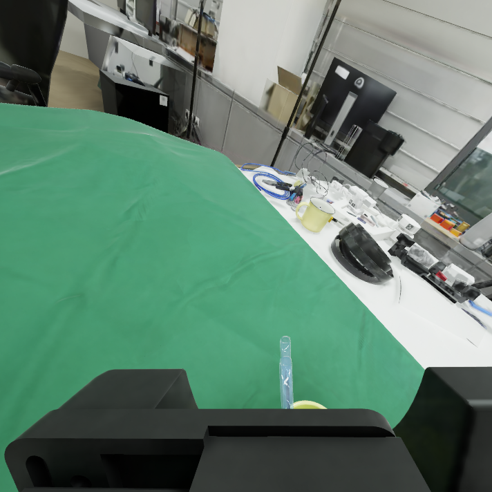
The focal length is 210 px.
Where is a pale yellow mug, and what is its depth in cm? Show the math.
Position in the image: (317, 216)
Endpoints: (300, 203), (326, 223)
Apparent size = √((326 - 300)² + (223 - 203)²) = 33 px
Actual size ≈ 11.0 cm
Depth = focal length · actual size / apparent size = 210 · 11.0 / 33 = 70.0 cm
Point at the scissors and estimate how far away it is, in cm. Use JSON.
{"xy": [284, 372], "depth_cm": 14.5}
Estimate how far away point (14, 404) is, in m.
0.192
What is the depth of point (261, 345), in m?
0.327
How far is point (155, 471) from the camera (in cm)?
3.5
